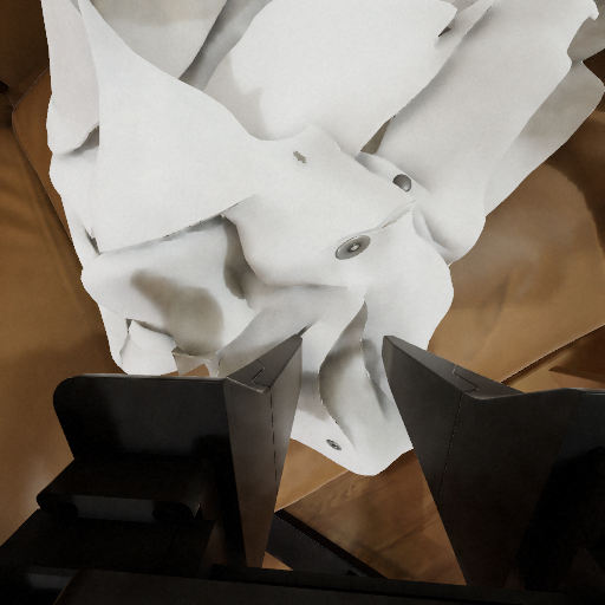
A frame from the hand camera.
1. Sideways and up-down adjustment to point the claw at pixel <2, 163>?
343 millimeters left, then 111 millimeters up
2. How far sideways must you move the gripper to be aligned with pixel <421, 271>?
35 millimeters right
3. how far is the hand from pixel <537, 155> at the finger tips
182 millimeters
